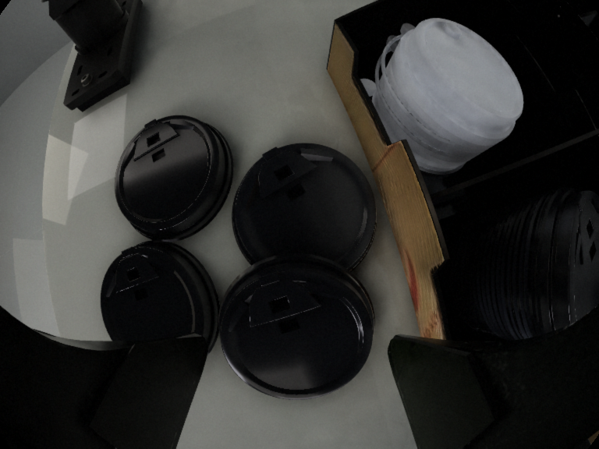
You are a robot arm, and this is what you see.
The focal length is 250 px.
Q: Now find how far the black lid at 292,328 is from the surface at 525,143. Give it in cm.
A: My estimate is 21.0 centimeters.
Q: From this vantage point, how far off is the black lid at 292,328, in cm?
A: About 12.3 centimeters from the camera.
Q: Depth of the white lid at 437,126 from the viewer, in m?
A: Around 0.115 meters.
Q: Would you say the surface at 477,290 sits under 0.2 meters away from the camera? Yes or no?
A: Yes
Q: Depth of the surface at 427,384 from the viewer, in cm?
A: Estimated at 6.4 centimeters.
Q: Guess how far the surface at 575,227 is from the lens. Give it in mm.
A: Approximately 62 millimeters.
